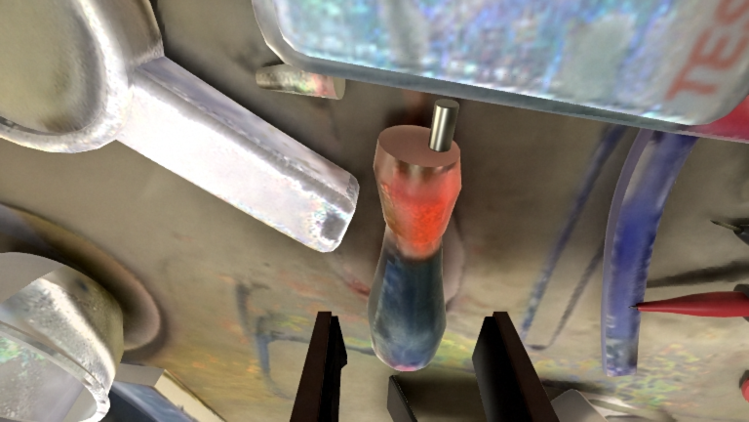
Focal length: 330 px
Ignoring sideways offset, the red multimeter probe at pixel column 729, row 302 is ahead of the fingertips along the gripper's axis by 0.013 m.
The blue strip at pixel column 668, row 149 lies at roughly 0.096 m from the camera.
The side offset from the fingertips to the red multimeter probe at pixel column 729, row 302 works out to 0.119 m to the right.
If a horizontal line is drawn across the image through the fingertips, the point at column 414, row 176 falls above it.
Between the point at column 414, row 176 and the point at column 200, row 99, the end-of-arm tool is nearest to the point at column 414, row 176.
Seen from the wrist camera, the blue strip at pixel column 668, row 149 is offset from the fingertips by 0.074 m to the right.
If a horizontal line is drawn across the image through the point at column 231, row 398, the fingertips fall above it.
